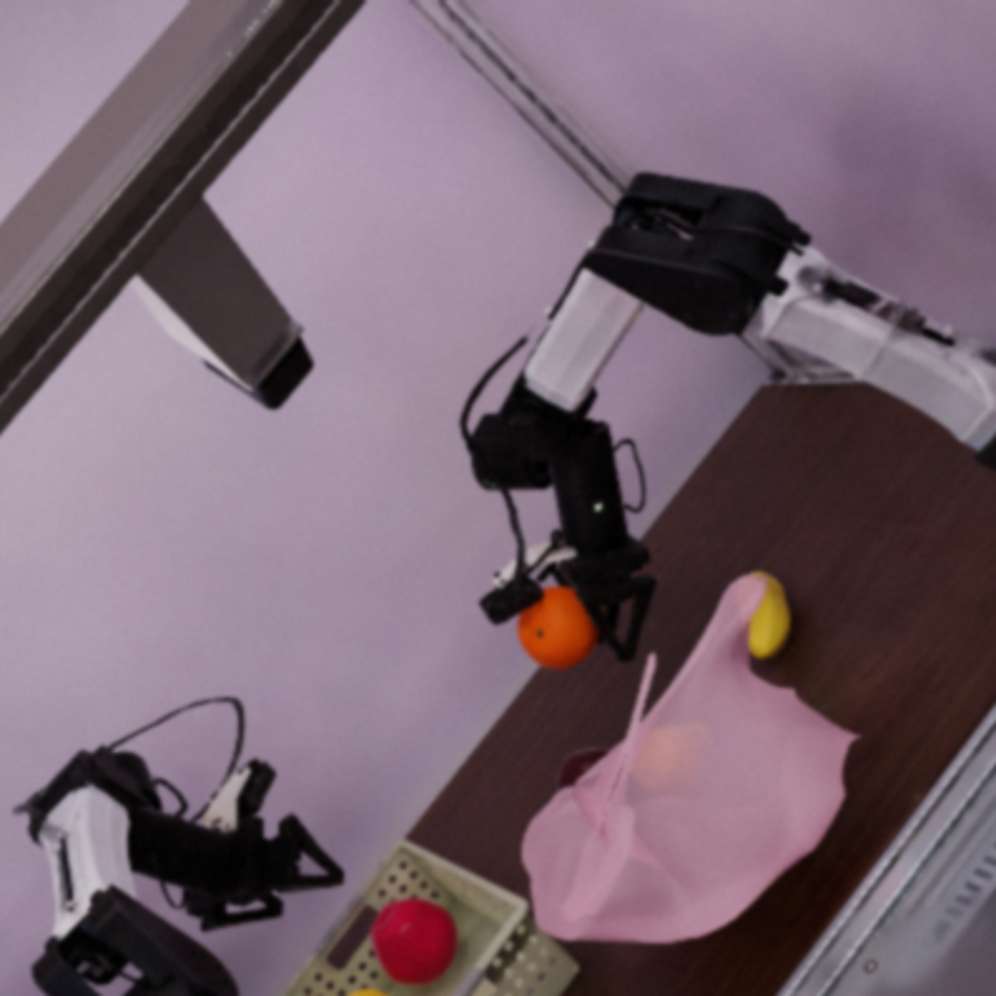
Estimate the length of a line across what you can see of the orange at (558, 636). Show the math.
Real span ≈ 6.5 cm
Endpoints: (537, 602), (576, 664)
Apparent span = √((576 − 537)² + (664 − 602)²) = 73 px
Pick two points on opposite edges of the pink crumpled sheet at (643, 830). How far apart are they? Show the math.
Real span ≈ 26.8 cm
Endpoints: (537, 924), (797, 695)
Apparent span = √((797 − 537)² + (924 − 695)²) = 346 px
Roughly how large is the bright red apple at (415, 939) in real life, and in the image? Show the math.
Real span ≈ 8.1 cm
Endpoints: (415, 898), (415, 985)
Apparent span = 985 − 898 = 87 px
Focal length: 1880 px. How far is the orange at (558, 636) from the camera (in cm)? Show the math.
Distance from the camera = focal length × real span ÷ apparent span = 1880 × 6.5 ÷ 73 = 167.4 cm
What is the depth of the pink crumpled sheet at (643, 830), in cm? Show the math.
Distance from the camera = focal length × real span ÷ apparent span = 1880 × 26.8 ÷ 346 = 145.6 cm
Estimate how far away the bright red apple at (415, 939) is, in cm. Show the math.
Distance from the camera = focal length × real span ÷ apparent span = 1880 × 8.1 ÷ 87 = 175.0 cm
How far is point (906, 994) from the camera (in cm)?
126.5
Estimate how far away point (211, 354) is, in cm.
94.8
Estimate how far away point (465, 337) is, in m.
2.039
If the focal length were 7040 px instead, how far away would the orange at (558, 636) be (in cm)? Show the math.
Distance from the camera = focal length × real span ÷ apparent span = 7040 × 6.5 ÷ 73 = 626.8 cm
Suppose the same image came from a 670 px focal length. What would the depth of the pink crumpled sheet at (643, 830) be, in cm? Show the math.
Distance from the camera = focal length × real span ÷ apparent span = 670 × 26.8 ÷ 346 = 51.9 cm
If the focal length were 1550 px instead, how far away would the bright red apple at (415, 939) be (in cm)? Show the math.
Distance from the camera = focal length × real span ÷ apparent span = 1550 × 8.1 ÷ 87 = 144.3 cm
